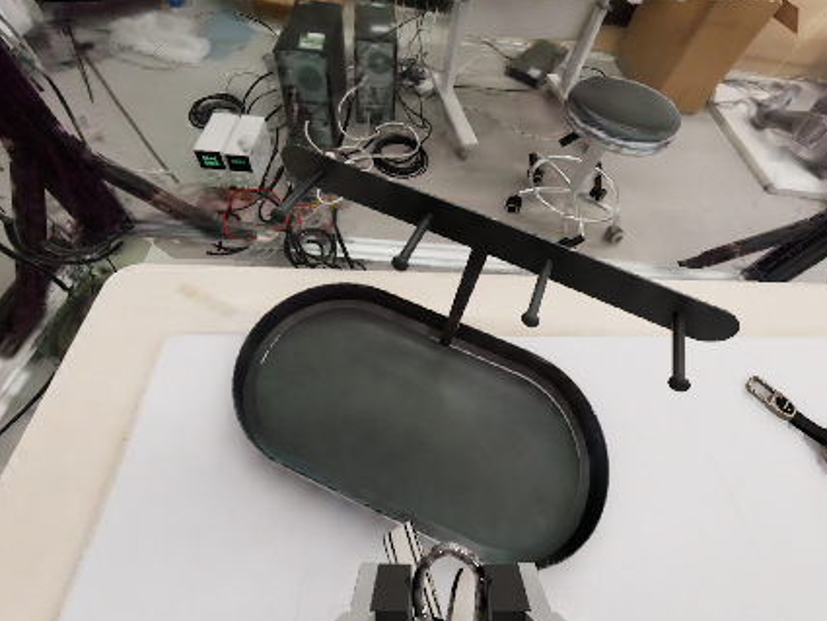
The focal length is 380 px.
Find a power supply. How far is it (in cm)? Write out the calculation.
Pixel: (253, 133)
Edges: (235, 185), (262, 116)
Apparent size = sqrt((262 - 235)**2 + (185 - 116)**2) = 74 px
Real size ~ 24.1 cm
Distance = focal length * real size / apparent size = 380 * 24.1 / 74 = 123.8 cm
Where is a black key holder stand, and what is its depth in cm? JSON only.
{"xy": [392, 446], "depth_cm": 29.9}
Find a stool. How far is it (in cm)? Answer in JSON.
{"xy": [611, 123], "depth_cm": 96.9}
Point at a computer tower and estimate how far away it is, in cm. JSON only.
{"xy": [306, 49], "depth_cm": 119.3}
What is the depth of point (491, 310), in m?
0.411
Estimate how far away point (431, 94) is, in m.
1.770
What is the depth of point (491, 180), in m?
1.471
